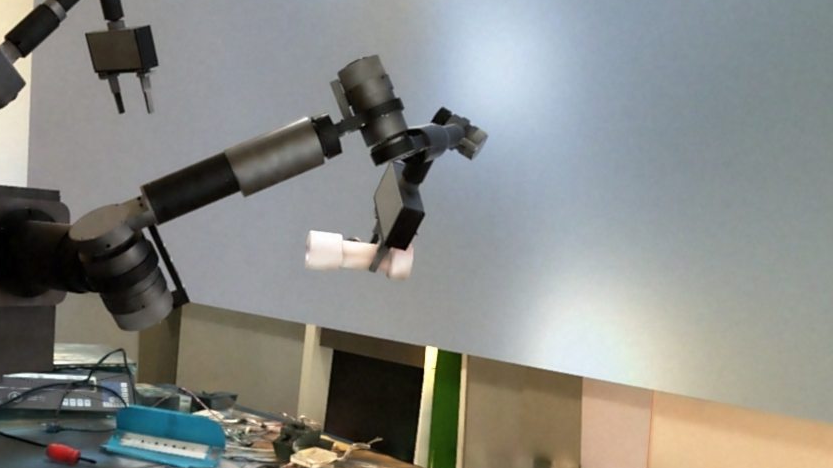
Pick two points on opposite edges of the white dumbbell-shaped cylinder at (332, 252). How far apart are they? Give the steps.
Actual size ≈ 12.9 cm
Edge pixels: (306, 249), (373, 257)
Size in pixels = sqrt((373 - 306)^2 + (257 - 249)^2) = 67 px
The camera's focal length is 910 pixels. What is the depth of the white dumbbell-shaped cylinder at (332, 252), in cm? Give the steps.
Distance = focal length * actual size / size in pixels = 910 * 12.9 / 67 = 175.2 cm
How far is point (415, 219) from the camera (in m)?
1.556
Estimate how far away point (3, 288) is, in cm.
128.3
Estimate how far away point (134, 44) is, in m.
1.846
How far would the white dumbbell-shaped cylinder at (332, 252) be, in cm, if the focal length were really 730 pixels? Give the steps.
Distance = focal length * actual size / size in pixels = 730 * 12.9 / 67 = 140.6 cm
